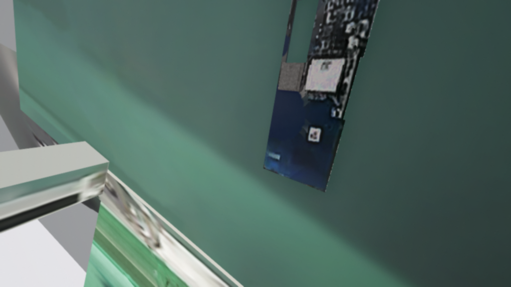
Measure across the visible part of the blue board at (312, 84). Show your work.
True size ≈ 3.6 cm
Opposite edges: (279, 75), (349, 95)
Size in pixels = sqrt((349 - 279)^2 + (95 - 75)^2) = 73 px
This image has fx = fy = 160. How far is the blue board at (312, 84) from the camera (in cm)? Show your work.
Depth = focal length * true size / size in pixels = 160 * 3.6 / 73 = 7.9 cm
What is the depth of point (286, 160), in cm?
9.1
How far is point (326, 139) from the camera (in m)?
0.078
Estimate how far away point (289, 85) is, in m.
0.083
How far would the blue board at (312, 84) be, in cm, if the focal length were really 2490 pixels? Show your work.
Depth = focal length * true size / size in pixels = 2490 * 3.6 / 73 = 122.8 cm
